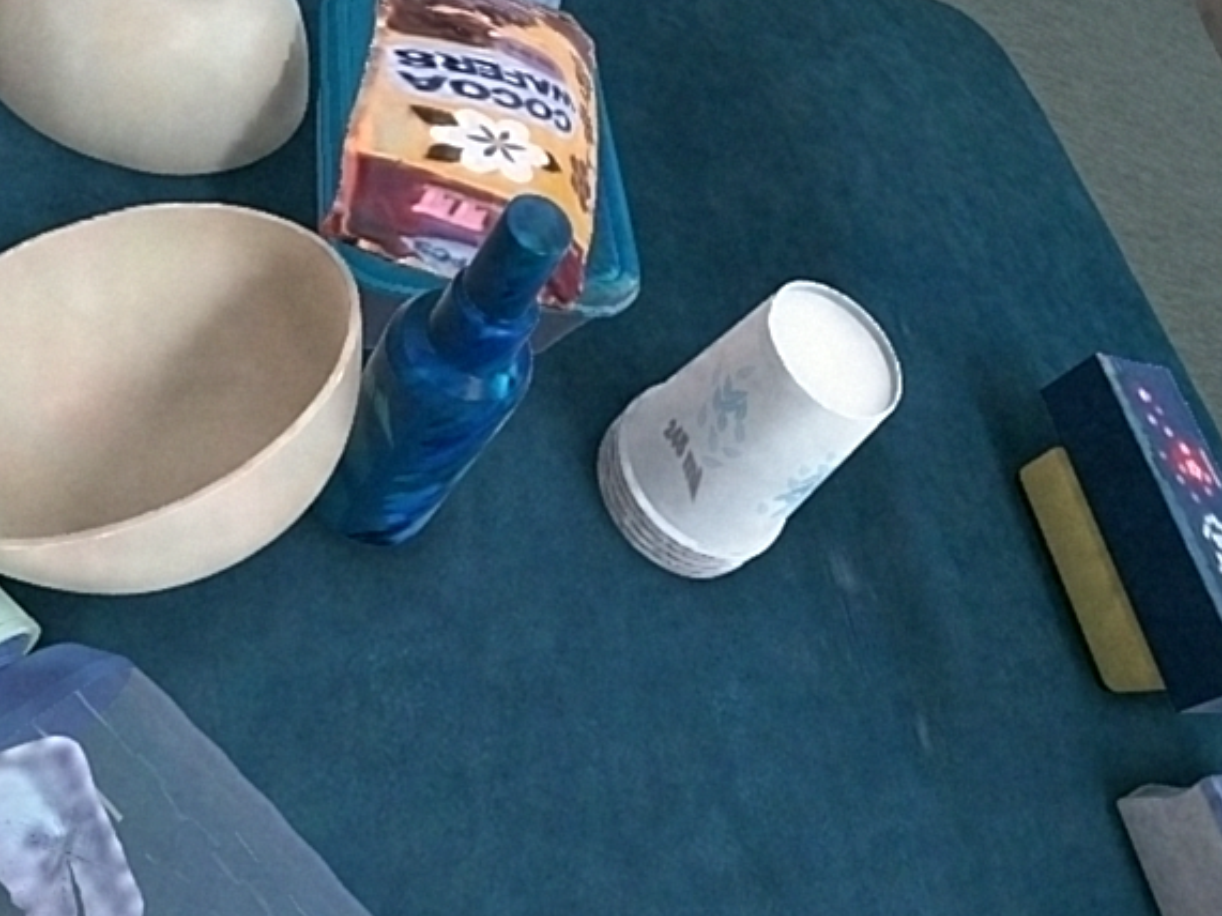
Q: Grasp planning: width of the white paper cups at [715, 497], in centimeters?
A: Roughly 6.0 centimetres
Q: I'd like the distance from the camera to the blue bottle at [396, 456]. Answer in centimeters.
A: Roughly 27.3 centimetres
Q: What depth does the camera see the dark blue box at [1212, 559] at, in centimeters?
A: Roughly 43.7 centimetres
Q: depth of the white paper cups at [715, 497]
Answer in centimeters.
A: Roughly 34.7 centimetres
